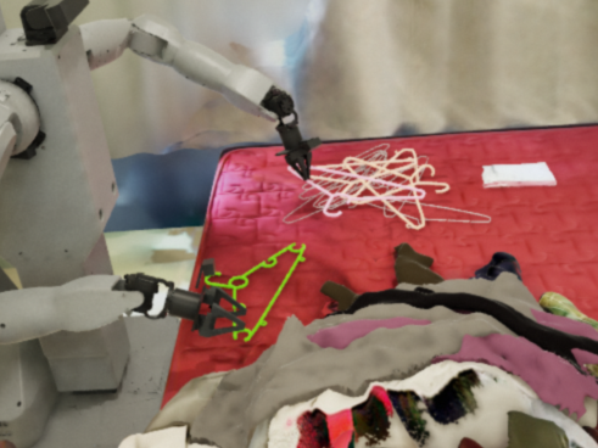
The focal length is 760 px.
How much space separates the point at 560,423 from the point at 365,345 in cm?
37.4

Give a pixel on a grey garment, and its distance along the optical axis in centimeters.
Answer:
(273, 371), 146.7 centimeters

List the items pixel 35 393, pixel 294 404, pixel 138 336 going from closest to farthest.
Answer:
pixel 294 404
pixel 35 393
pixel 138 336

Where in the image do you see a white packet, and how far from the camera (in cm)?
(536, 174), 227.8 cm

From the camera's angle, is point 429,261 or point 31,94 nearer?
point 31,94

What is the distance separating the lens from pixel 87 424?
1.866m

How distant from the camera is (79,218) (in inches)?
64.46

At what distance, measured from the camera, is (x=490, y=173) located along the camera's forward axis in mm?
2304

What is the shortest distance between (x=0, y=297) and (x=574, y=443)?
111.5cm

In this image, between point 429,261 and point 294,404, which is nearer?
point 294,404

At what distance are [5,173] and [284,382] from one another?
28.73 inches

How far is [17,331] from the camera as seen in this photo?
1.507m

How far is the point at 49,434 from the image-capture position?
184.9cm

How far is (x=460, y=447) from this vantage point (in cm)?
131.6

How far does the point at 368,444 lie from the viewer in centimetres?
138.6

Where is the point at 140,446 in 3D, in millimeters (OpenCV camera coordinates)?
(-299, 419, 1443)

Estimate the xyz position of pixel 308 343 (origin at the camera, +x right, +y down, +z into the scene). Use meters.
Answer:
(0.020, 0.242, 1.537)

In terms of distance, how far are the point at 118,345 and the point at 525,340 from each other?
40.09 inches

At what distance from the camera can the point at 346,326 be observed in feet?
4.987
